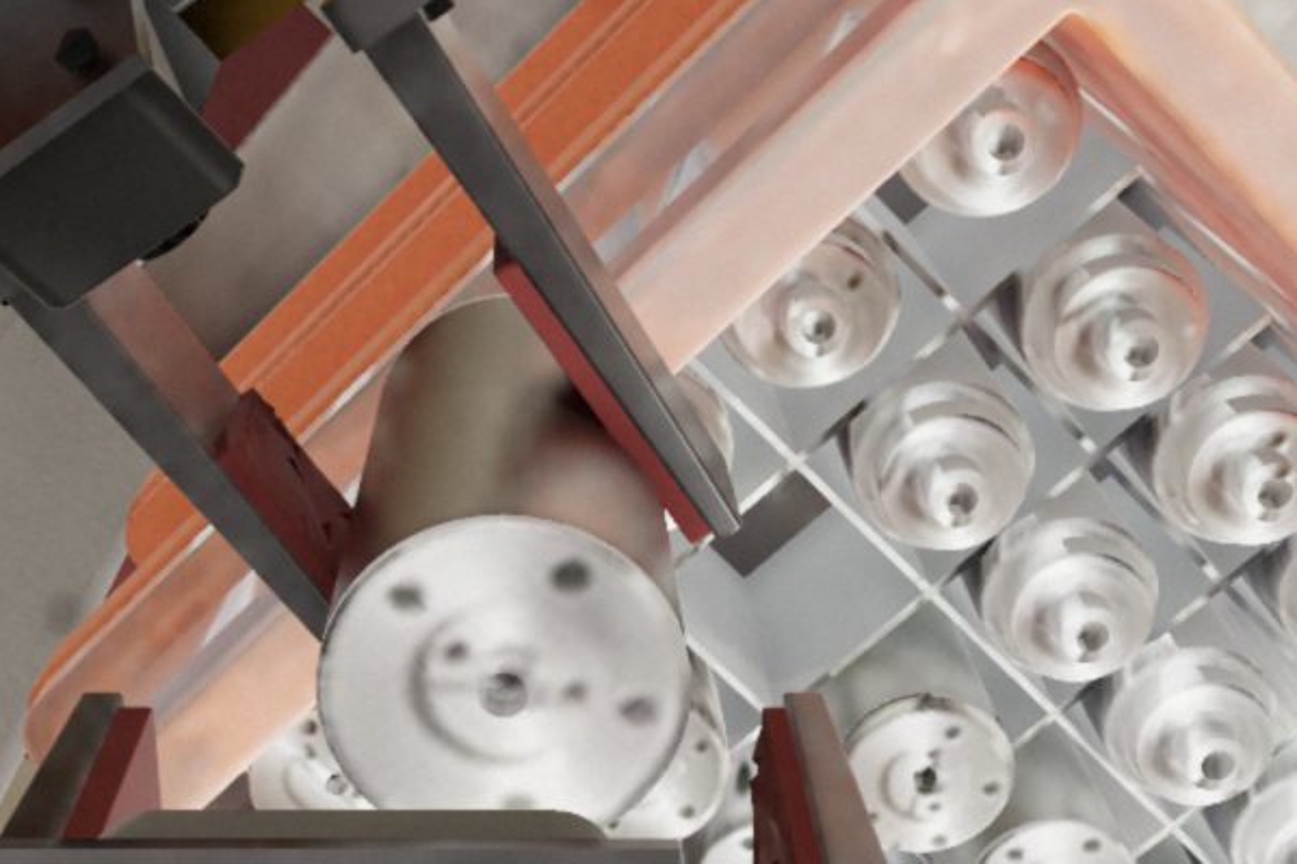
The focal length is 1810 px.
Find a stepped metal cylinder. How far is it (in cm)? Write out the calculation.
Position in the image: (1198, 676)
Endpoints: (1121, 772), (1260, 668)
Size in the image = √((1260 − 1121)² + (772 − 668)²) = 174 px
Physical size ≈ 3.9 cm
Distance = focal length × physical size / size in the image = 1810 × 3.9 / 174 = 40.6 cm
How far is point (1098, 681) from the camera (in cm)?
41.0
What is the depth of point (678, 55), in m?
0.429
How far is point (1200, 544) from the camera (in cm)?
41.8
